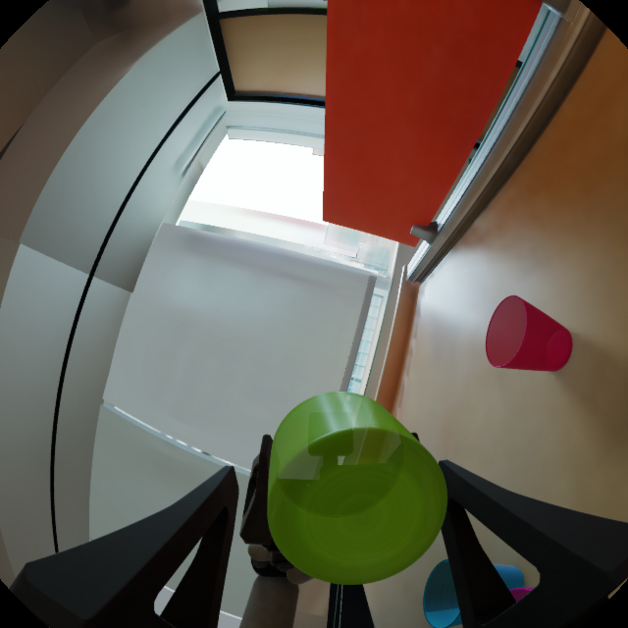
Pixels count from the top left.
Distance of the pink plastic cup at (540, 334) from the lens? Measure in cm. 20.8 centimetres
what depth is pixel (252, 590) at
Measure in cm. 20.4 centimetres
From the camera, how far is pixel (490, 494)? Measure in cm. 5.4 centimetres
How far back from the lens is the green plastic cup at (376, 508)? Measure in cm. 6.3 centimetres
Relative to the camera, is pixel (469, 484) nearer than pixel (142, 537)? no
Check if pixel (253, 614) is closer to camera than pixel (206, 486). no
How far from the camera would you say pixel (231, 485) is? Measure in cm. 8.0 centimetres
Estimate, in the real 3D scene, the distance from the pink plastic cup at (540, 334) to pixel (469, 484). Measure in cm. 22.4 centimetres
